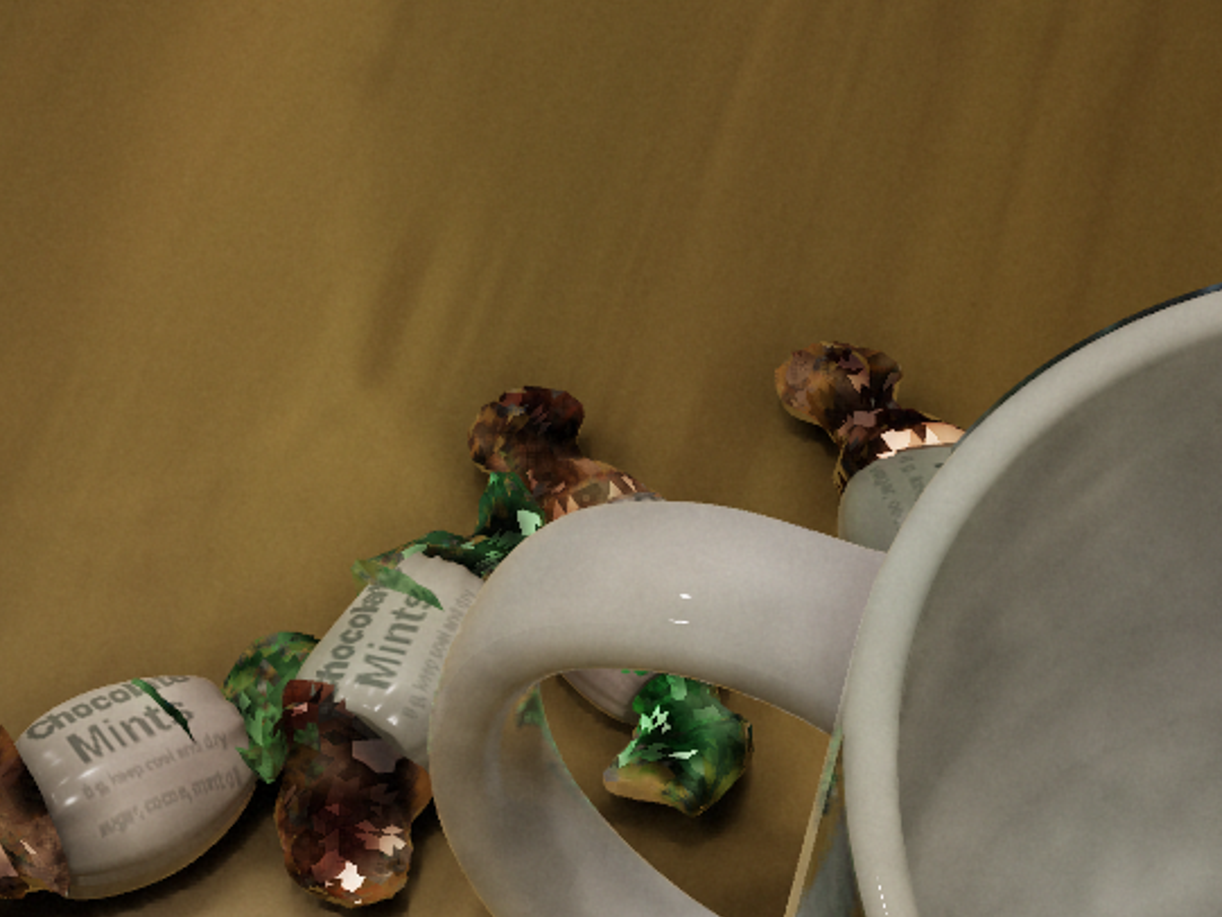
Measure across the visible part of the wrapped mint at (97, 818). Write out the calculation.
Actual span ≈ 2.0 cm
Opposite edges: (61, 703), (121, 893)
Apparent span = √((121 - 61)² + (893 - 703)²) = 199 px
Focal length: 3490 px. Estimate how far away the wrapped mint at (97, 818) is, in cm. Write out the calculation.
Depth = focal length × actual span / apparent span = 3490 × 2.0 / 199 = 35.1 cm
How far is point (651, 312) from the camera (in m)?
0.41
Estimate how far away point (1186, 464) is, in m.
0.32
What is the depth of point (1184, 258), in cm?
42.4
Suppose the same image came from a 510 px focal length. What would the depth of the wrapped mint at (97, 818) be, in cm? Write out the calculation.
Depth = focal length × actual span / apparent span = 510 × 2.0 / 199 = 5.1 cm
